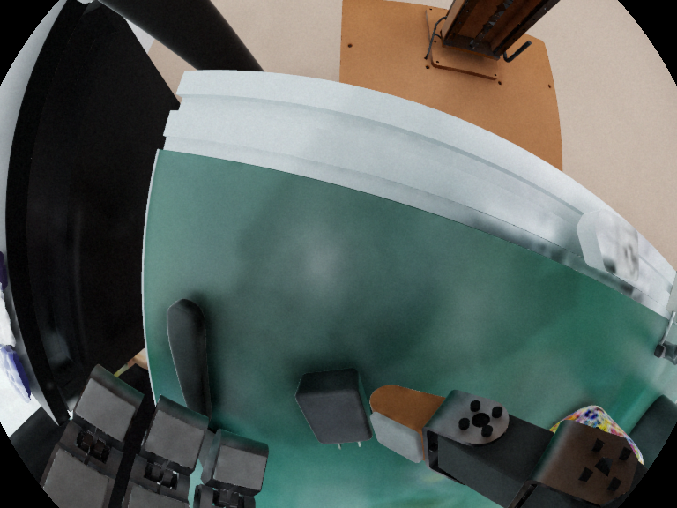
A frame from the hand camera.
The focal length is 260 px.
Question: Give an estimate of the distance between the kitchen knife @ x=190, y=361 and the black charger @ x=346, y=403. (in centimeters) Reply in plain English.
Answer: The distance is about 8.5 centimetres.

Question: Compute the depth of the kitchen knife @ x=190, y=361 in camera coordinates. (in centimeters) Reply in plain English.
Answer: Somewhere near 11.7 centimetres.

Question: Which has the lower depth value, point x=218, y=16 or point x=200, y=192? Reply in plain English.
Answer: Point x=200, y=192 is closer.

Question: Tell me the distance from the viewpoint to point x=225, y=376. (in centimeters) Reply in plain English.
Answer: Point x=225, y=376 sits about 13.7 centimetres away.

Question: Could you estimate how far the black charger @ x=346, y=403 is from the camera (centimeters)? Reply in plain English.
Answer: Somewhere near 11.1 centimetres.

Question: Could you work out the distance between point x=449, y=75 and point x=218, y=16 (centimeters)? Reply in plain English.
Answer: Best guess: 47.9 centimetres.

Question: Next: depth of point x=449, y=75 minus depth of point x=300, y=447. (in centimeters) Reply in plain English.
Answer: 30.6 centimetres behind.

